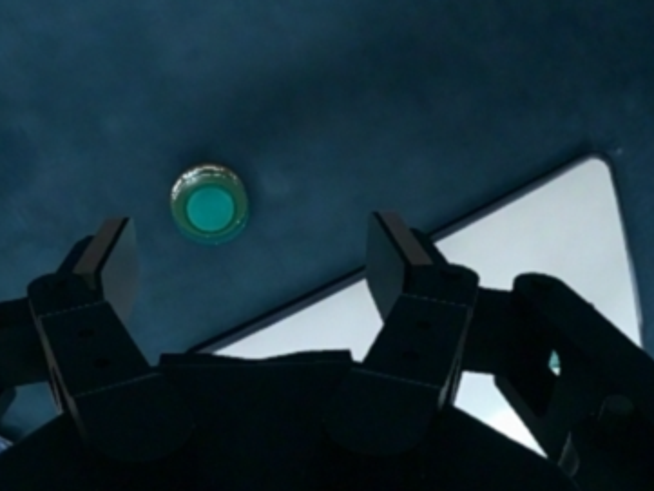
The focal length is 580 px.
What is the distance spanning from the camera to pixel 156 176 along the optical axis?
0.738 ft

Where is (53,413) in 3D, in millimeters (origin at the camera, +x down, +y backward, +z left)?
(88, -265, 138)

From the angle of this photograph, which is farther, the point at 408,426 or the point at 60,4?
the point at 60,4

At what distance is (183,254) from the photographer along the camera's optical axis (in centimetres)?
24.0

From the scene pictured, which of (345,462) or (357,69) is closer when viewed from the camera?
(345,462)

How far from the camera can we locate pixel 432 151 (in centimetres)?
23.9

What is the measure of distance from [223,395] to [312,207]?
166 millimetres

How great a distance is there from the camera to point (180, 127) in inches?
8.61

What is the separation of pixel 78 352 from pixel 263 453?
3.1cm

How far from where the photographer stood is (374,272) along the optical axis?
152mm

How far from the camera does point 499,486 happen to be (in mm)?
65

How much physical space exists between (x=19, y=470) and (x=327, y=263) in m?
0.20

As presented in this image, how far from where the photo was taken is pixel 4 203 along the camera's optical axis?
0.716ft

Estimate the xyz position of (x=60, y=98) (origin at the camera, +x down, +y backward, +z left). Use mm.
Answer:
(-58, -206, 104)

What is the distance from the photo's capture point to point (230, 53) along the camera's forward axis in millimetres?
210

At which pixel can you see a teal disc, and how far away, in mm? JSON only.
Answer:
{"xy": [200, 209], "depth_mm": 220}

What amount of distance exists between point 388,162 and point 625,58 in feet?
0.41

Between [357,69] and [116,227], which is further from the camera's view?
[357,69]
